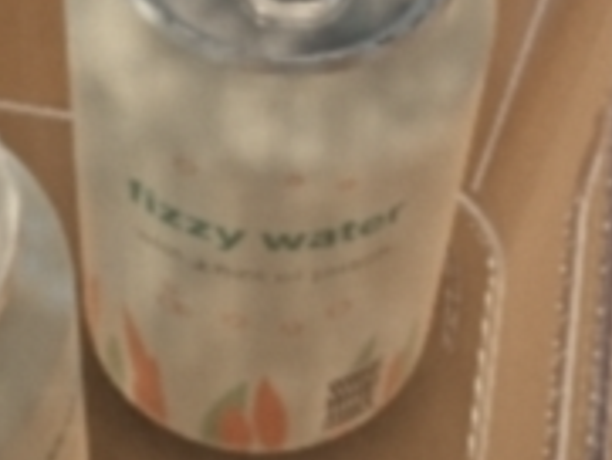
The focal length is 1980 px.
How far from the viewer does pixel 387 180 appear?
11.57 inches

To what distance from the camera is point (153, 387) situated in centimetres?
35.4

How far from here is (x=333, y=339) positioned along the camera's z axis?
331 mm

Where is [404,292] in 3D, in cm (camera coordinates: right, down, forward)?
(1.6, 1.0, 33.2)

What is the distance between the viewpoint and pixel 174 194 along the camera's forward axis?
29.6cm

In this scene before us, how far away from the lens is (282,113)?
0.279 m

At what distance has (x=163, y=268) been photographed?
316mm

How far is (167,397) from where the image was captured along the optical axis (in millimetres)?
354

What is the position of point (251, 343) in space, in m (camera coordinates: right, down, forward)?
(-0.009, 0.019, 0.328)

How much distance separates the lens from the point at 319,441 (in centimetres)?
36.4

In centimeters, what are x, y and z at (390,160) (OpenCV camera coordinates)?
(1.2, -1.0, 28.9)

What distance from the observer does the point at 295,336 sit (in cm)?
32.7
